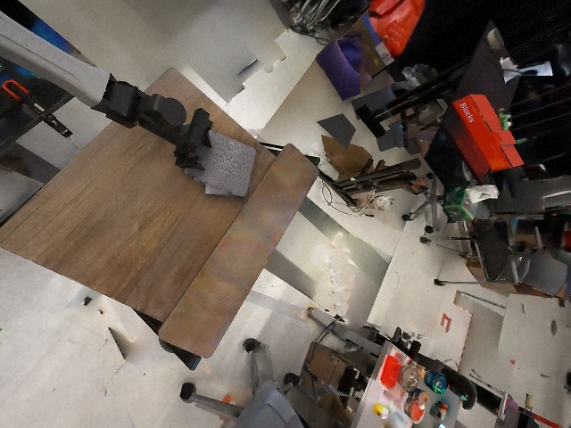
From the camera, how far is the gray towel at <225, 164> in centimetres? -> Roughly 75.2 centimeters
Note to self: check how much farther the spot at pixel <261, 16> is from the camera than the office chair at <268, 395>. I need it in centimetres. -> Roughly 62.9 centimeters
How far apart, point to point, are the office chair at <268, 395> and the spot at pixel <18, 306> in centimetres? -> Roughly 115.0 centimeters
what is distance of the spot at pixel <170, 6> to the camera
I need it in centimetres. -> Roughly 140.9 centimeters
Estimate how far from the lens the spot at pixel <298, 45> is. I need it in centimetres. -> Roughly 182.2 centimeters
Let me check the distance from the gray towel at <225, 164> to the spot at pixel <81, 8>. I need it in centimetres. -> Roughly 130.1 centimeters
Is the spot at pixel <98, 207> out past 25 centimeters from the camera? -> Yes
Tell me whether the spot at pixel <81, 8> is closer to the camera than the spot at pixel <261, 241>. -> No
